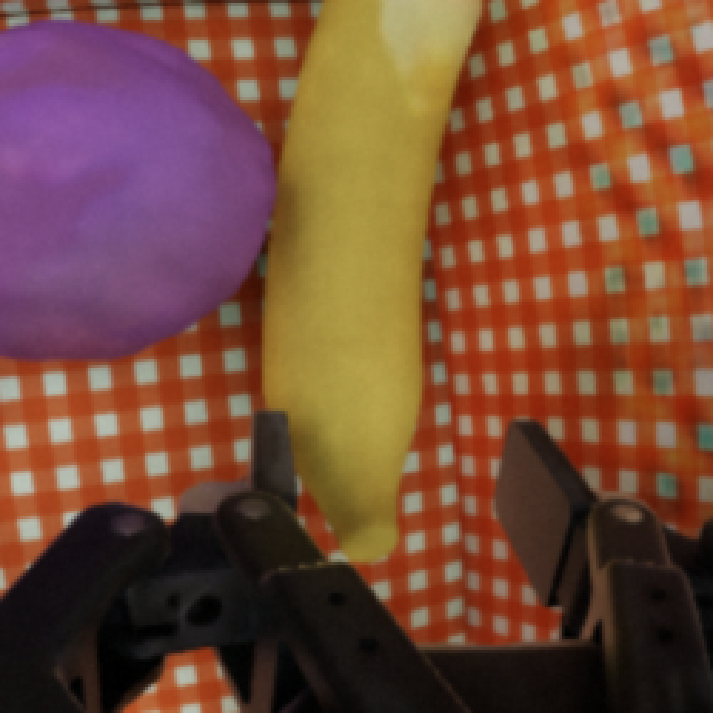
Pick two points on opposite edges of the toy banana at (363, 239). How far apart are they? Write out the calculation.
Actual span ≈ 3.4 cm
Opposite edges: (271, 225), (424, 249)
Apparent span = sqrt((424 - 271)^2 + (249 - 225)^2) = 155 px
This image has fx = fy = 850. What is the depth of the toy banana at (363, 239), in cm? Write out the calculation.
Depth = focal length * actual span / apparent span = 850 * 3.4 / 155 = 18.6 cm
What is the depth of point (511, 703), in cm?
8.8
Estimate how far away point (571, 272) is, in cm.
17.2
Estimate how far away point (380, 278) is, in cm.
17.2
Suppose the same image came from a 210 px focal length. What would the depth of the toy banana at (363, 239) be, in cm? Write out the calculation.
Depth = focal length * actual span / apparent span = 210 * 3.4 / 155 = 4.6 cm
